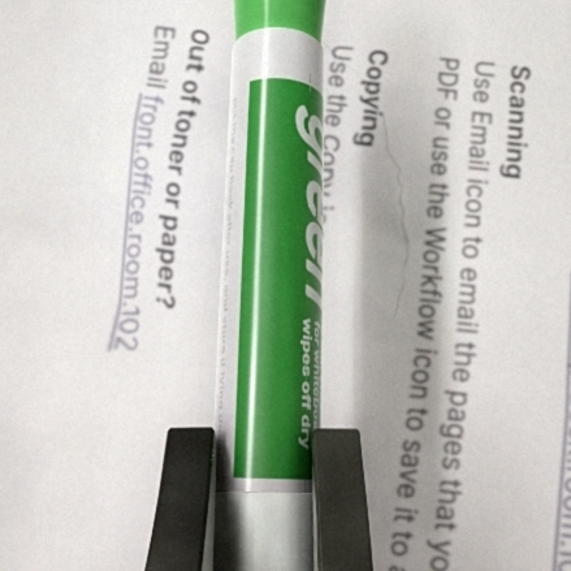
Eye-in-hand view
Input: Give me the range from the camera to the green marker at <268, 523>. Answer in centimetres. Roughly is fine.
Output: 11 cm
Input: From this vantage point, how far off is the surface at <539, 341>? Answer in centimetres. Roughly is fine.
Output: 17 cm
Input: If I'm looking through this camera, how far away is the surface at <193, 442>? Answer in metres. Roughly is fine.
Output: 0.11 m
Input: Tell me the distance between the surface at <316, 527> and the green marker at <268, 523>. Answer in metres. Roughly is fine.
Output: 0.01 m
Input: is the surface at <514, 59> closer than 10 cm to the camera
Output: no
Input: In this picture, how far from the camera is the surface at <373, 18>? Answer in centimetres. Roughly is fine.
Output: 19 cm
